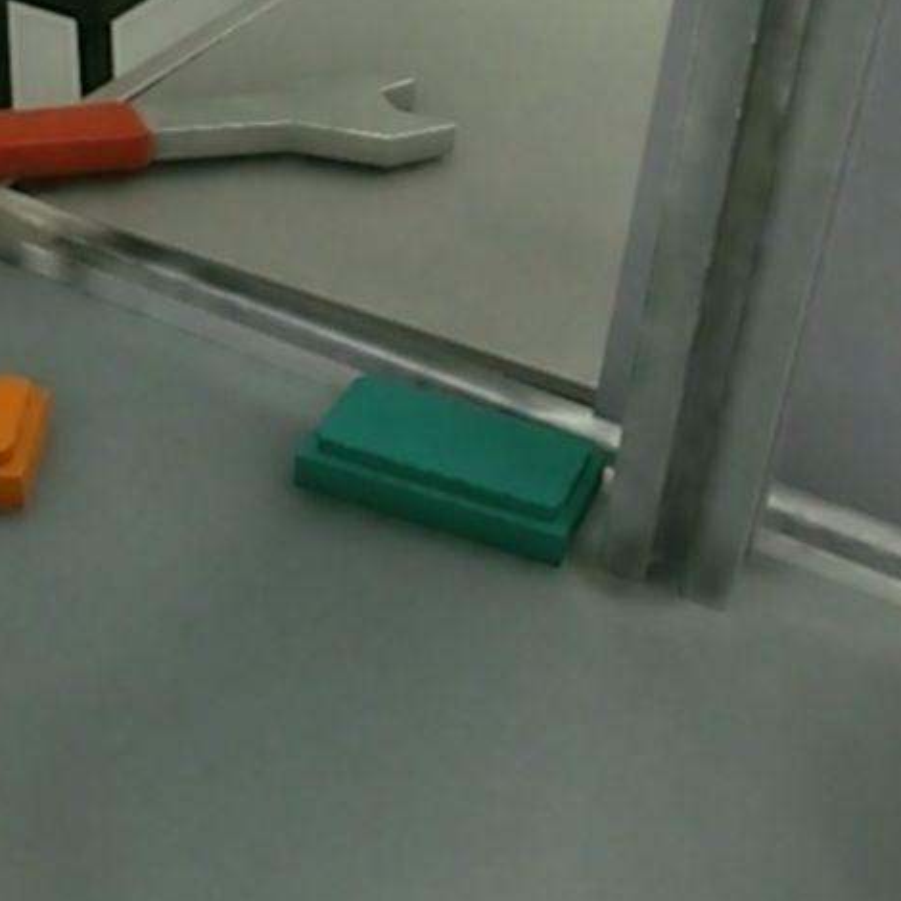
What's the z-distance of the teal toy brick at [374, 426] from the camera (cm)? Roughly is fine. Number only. 37
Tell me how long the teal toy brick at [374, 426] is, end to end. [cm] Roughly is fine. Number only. 6
